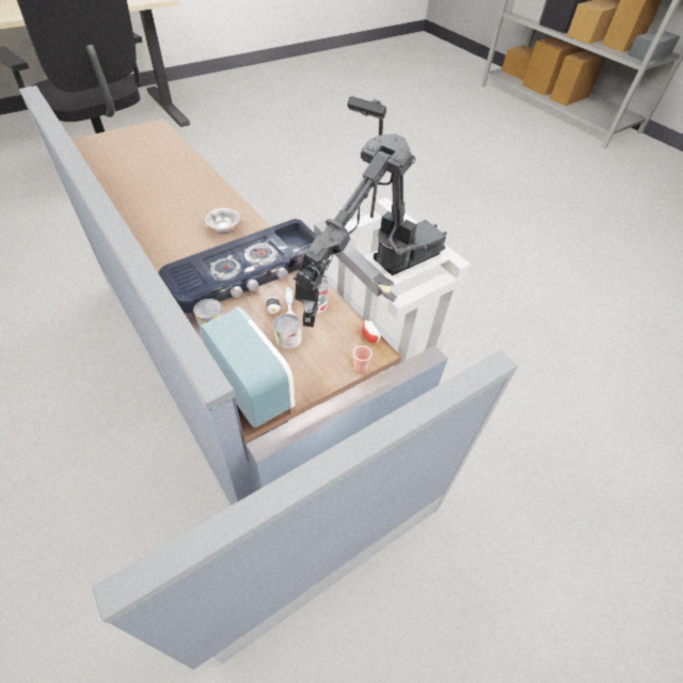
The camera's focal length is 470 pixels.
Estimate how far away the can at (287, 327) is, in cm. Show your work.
True size ≈ 8.4 cm
Endpoints: (286, 313), (289, 348)
Size in pixels = √((289 - 286)² + (348 - 313)²) = 35 px
Distance = focal length × true size / size in pixels = 470 × 8.4 / 35 = 112.8 cm
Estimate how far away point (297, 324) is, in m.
1.10
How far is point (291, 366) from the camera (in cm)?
108.0
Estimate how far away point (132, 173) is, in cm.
156.7
